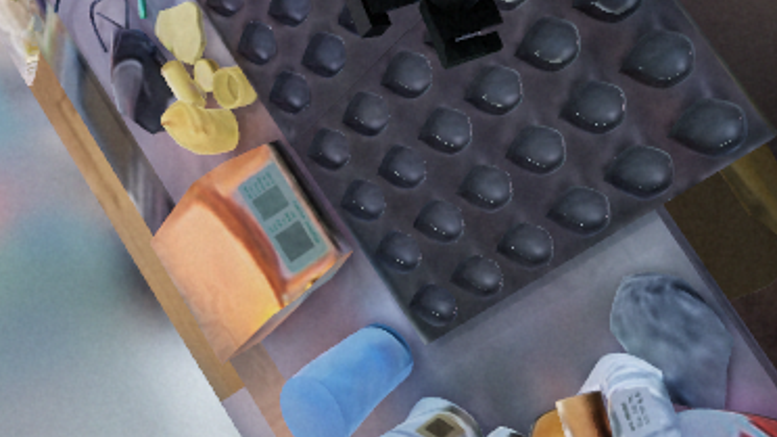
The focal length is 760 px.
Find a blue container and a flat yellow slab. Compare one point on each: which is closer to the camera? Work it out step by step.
Blue container: at (362, 358), depth ≈ 117.2 cm
Flat yellow slab: at (180, 30), depth ≈ 132.9 cm
Compare the depths: 117.2 < 132.9
Answer: blue container
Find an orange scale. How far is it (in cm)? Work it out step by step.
Pixel: (218, 256)
Edge pixels: (201, 177), (290, 311)
Size in the image = √((290 - 201)² + (311 - 177)²) = 161 px
Real size ≈ 27.3 cm
Depth = focal length · real size / size in the image = 760 · 27.3 / 161 = 128.9 cm
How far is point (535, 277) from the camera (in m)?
1.058
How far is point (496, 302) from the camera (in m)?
1.106
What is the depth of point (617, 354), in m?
1.027
